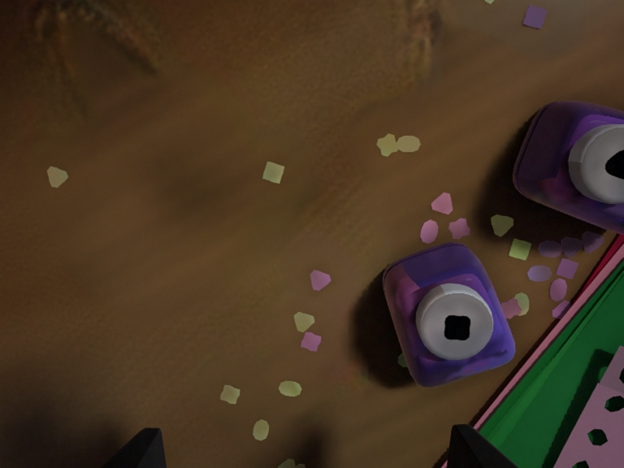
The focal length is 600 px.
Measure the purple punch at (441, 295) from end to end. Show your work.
True size ~ 3.2 cm
Edges: (425, 248), (468, 376)
Size in the image = sqrt((468 - 425)**2 + (376 - 248)**2) = 135 px
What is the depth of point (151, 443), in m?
0.10
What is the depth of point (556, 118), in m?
0.13
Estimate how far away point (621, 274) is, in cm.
14.7
